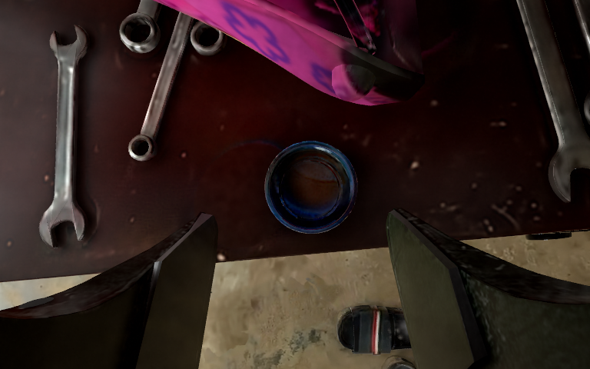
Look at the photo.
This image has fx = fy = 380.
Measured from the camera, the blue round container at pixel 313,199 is 187 mm away.
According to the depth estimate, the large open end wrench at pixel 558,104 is 189 mm from the camera.
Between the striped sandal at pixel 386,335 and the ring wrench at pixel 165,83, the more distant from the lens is the striped sandal.
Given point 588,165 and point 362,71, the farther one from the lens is point 588,165.
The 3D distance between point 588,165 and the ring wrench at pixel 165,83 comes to 211 mm.
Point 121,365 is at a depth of 78 mm.
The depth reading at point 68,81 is 195 mm.
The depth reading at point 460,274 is 86 mm.
